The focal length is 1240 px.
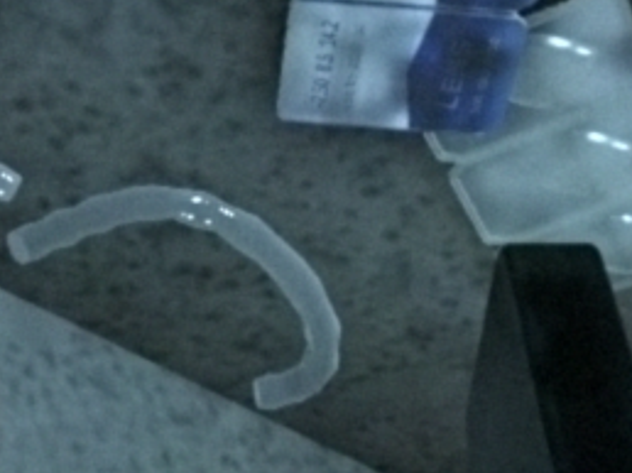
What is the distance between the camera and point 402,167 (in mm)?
276

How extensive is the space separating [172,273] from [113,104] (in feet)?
0.17

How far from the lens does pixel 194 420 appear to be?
1.028 feet

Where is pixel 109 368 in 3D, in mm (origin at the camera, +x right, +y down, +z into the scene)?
(-51, 33, 303)

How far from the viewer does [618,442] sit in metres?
0.08

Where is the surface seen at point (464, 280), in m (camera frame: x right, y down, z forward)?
(0.035, 0.011, 0.303)

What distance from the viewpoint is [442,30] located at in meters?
0.24

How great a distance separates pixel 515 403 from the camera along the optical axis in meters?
0.09

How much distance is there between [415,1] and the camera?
0.23 meters

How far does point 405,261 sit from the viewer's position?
0.30m

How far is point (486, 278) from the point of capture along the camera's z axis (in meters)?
0.30

